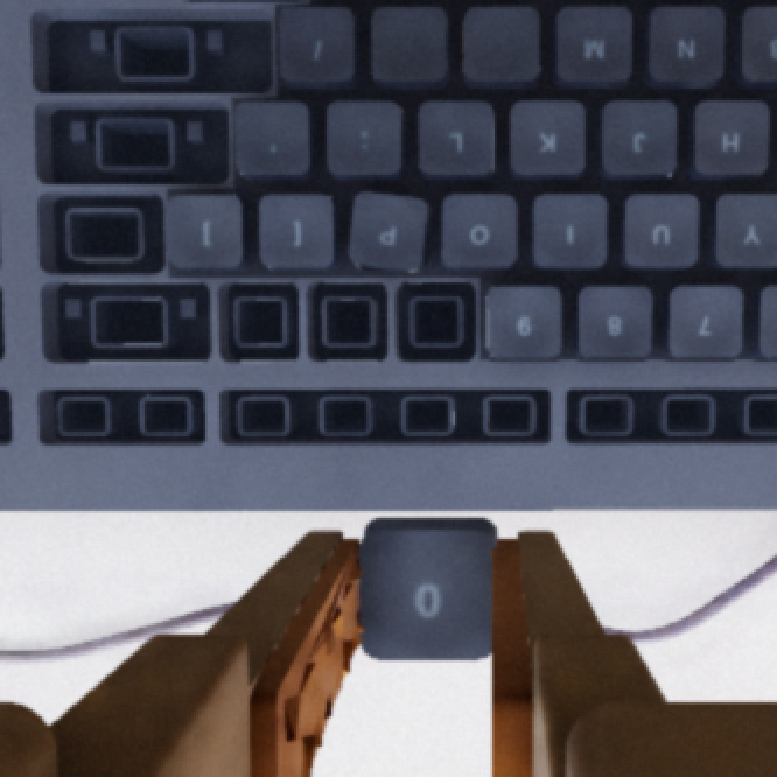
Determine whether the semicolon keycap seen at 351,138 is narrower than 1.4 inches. yes
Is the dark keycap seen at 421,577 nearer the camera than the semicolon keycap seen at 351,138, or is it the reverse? dark keycap
